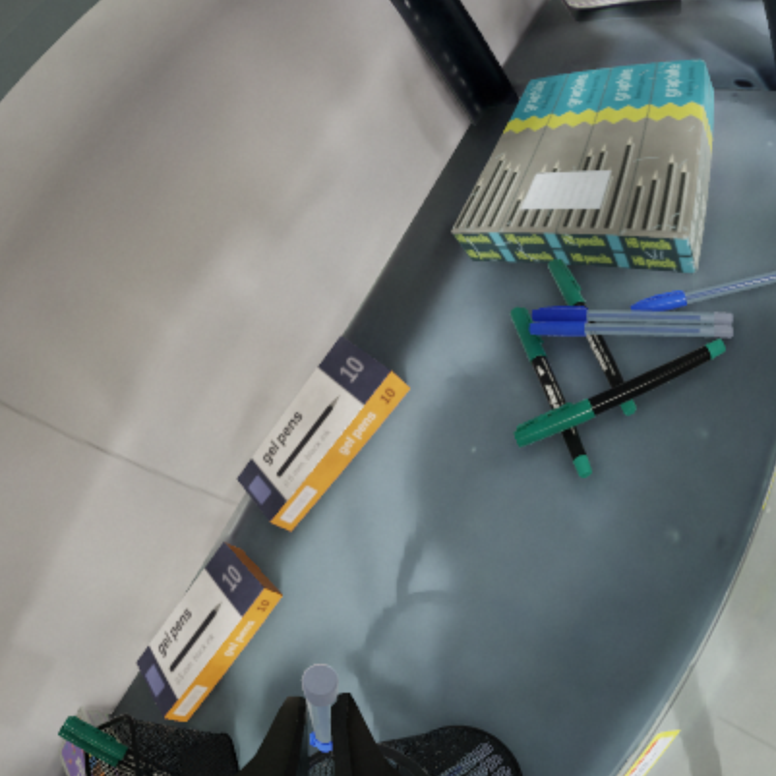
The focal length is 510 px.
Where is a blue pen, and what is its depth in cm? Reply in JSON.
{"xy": [314, 686], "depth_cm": 8.8}
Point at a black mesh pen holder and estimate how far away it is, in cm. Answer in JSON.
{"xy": [223, 747], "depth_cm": 31.5}
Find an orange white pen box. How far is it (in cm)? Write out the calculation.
Location: (349, 417)
Endpoints: (257, 506), (377, 360)
Apparent span = sqrt((377 - 257)**2 + (506 - 360)**2) = 189 px
Actual span ~ 15.6 cm
Depth = focal length * actual span / apparent span = 510 * 15.6 / 189 = 42.1 cm
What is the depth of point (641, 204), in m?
0.289
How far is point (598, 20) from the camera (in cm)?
48.5
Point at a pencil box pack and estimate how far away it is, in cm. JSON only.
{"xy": [608, 173], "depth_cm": 32.1}
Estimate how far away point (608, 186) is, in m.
0.315
